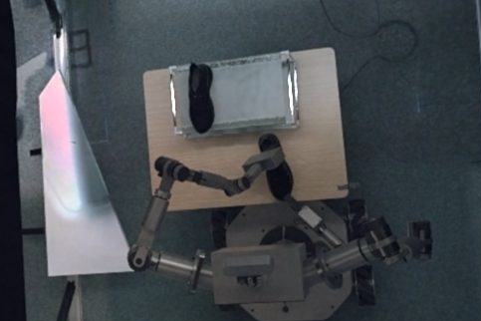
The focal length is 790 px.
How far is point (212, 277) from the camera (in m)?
2.653
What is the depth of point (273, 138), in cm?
308.8
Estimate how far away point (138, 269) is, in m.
2.628
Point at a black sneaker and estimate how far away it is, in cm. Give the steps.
Pixel: (201, 126)
Edges: (199, 63), (203, 133)
Size in pixels = √((203 - 199)² + (133 - 63)²) = 70 px
True size ≈ 26.6 cm
Depth = focal length × true size / size in pixels = 790 × 26.6 / 70 = 300.2 cm
